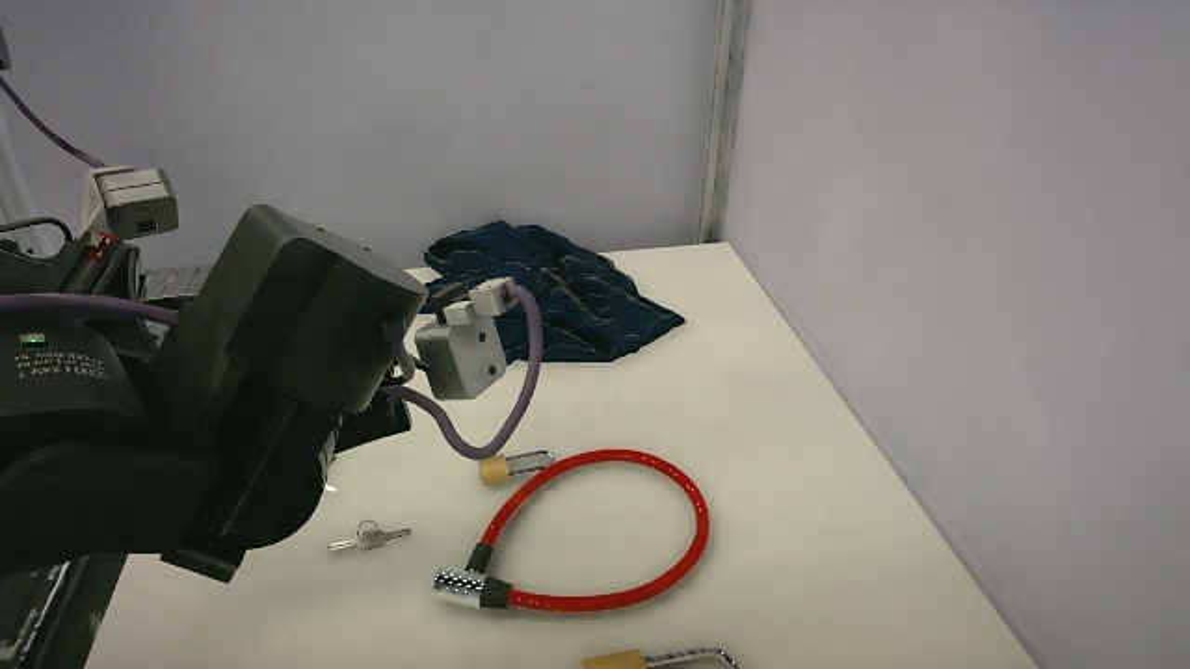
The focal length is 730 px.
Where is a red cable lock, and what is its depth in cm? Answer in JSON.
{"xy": [488, 591], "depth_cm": 57.7}
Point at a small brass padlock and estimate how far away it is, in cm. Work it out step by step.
Pixel: (493, 467)
Edge pixels: (479, 473), (553, 455)
Size in pixels = √((553 − 479)² + (473 − 455)²) = 76 px
Real size ≈ 7.5 cm
Depth = focal length × real size ÷ size in pixels = 730 × 7.5 ÷ 76 = 72.0 cm
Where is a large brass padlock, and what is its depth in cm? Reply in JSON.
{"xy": [605, 662], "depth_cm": 53.8}
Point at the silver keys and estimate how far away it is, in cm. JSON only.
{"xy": [367, 541], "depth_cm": 64.2}
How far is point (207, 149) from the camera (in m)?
0.948
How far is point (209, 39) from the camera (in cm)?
87.7
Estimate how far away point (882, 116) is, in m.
0.682
